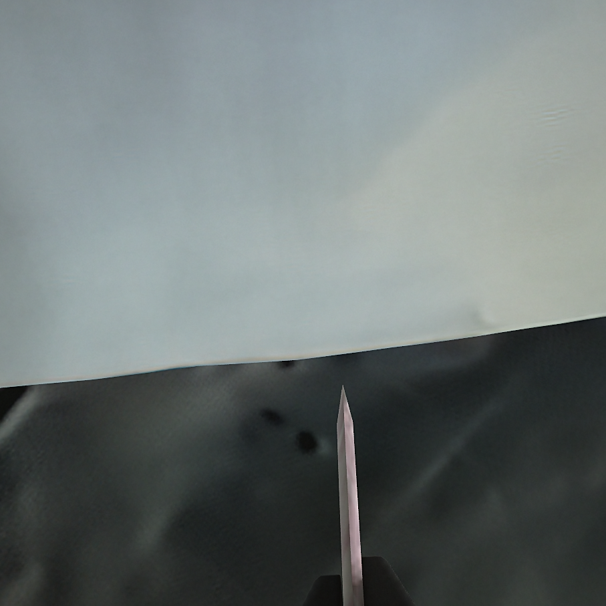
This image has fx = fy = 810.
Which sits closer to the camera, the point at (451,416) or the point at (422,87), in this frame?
point at (422,87)
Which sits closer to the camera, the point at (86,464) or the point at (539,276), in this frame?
point at (539,276)
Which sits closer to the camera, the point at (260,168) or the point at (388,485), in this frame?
point at (260,168)
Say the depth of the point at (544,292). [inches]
13.0
